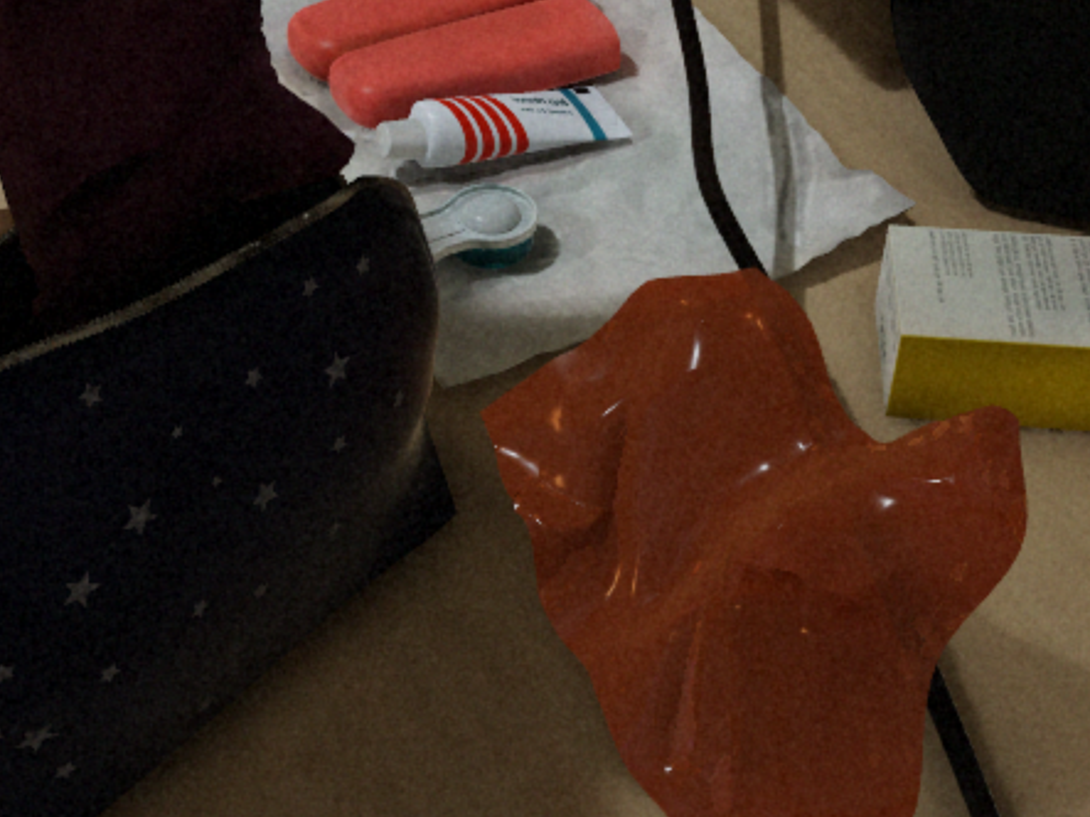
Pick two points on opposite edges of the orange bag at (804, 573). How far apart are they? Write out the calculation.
Actual size: about 12.7 cm
Edge pixels: (601, 327), (924, 718)
Size in the image = sqrt((924 - 601)^2 + (718 - 327)^2) = 507 px
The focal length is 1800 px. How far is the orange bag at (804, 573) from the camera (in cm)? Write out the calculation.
Distance from the camera = focal length * actual size / size in the image = 1800 * 12.7 / 507 = 45.1 cm
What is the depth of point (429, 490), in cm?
49.5
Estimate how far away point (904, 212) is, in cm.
60.7
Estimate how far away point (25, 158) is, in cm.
36.8
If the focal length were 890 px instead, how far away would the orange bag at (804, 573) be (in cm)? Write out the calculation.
Distance from the camera = focal length * actual size / size in the image = 890 * 12.7 / 507 = 22.3 cm
